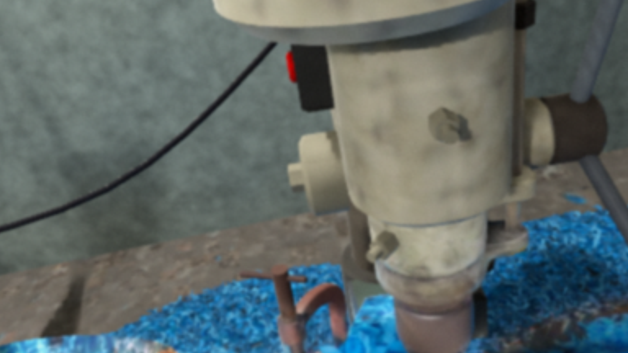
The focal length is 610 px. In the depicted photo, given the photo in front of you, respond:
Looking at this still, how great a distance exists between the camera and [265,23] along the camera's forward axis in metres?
0.264

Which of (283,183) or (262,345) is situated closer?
(262,345)

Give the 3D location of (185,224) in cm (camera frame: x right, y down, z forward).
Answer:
(-40.3, 15.2, 190.6)

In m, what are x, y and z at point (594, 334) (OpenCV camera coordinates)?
(0.609, 0.343, 1.310)

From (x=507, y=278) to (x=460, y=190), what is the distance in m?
1.244

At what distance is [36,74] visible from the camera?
162.3 cm

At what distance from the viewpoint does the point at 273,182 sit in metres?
1.881

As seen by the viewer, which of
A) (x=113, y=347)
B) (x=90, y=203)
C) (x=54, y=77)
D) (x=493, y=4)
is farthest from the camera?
(x=90, y=203)

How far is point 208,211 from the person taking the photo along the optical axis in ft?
6.219

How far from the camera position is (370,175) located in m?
0.357

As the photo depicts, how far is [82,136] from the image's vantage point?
5.648ft

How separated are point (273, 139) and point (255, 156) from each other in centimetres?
7.5

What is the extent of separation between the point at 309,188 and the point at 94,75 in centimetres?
137.7

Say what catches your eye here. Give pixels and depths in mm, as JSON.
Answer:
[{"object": "clamp screw", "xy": [290, 335], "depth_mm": 617}, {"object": "drill press feed lever", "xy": [587, 133], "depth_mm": 432}]

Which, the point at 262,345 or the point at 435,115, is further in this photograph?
the point at 262,345

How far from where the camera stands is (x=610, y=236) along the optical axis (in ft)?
5.217

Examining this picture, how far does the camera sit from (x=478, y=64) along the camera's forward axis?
0.315m

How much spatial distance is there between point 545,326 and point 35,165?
1.419 metres
